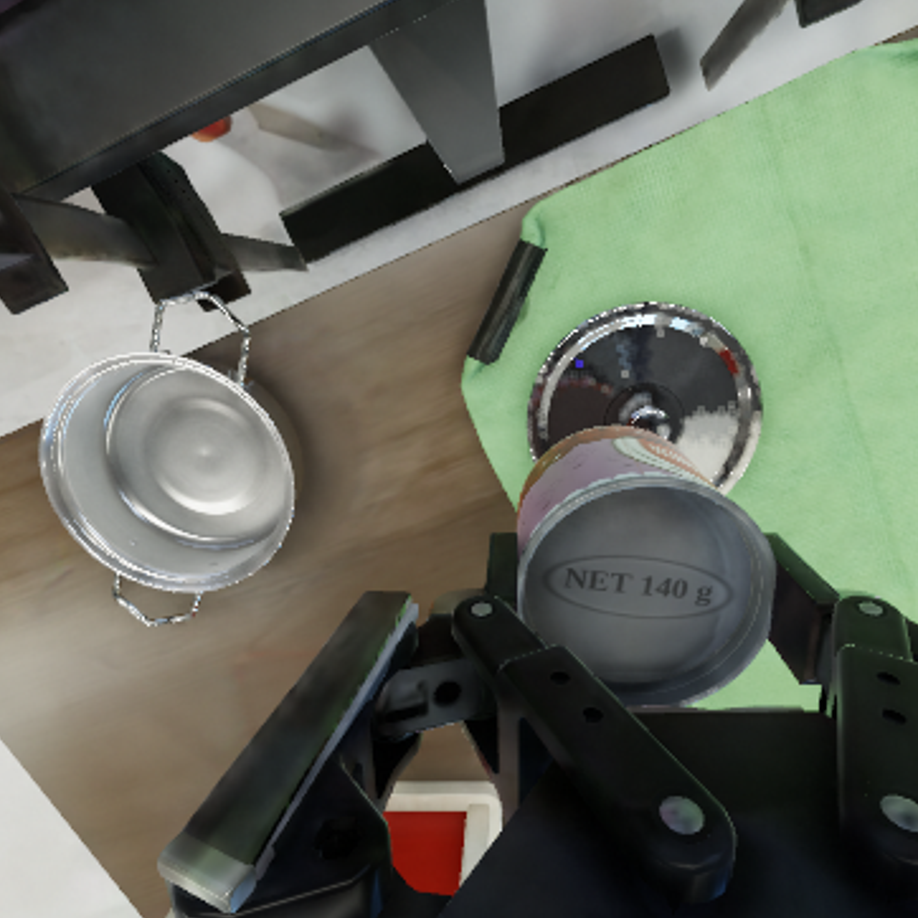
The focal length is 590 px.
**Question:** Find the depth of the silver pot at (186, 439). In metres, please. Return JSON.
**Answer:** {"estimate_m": 0.255}

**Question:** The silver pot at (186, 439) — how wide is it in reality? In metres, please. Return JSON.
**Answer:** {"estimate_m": 0.098}

